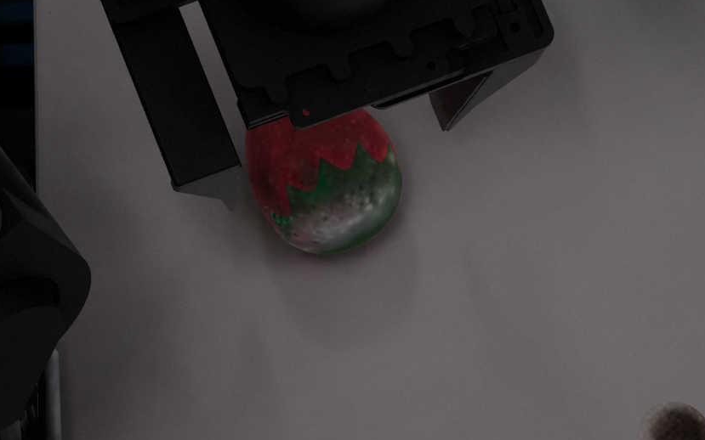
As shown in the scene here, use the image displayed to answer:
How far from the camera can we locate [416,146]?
976 millimetres

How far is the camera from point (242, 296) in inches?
37.30

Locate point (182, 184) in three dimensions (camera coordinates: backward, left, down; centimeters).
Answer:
(-84.4, 5.1, -1.1)

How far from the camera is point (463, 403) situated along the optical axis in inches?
36.47

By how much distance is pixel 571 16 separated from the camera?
1003 millimetres

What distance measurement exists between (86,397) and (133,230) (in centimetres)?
6.5

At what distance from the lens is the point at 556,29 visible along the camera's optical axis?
1.000 meters

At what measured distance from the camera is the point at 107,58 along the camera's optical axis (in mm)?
996

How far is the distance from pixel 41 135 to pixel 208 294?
87 millimetres

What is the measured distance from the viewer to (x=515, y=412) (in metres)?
0.925

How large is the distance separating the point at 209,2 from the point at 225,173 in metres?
0.055

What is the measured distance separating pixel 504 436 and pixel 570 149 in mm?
112

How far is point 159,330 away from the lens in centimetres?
94.1

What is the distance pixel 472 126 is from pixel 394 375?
10.0cm

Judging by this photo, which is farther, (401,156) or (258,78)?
(401,156)

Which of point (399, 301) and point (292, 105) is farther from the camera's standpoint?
point (399, 301)

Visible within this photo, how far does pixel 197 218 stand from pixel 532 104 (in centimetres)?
12.4

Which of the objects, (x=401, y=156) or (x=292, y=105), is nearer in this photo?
(x=292, y=105)

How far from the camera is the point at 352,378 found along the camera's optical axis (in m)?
0.931

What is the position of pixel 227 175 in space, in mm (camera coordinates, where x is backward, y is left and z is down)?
(-857, 38, -14)

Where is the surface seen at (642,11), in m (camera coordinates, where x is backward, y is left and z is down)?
(-1.003, -0.103, -0.074)
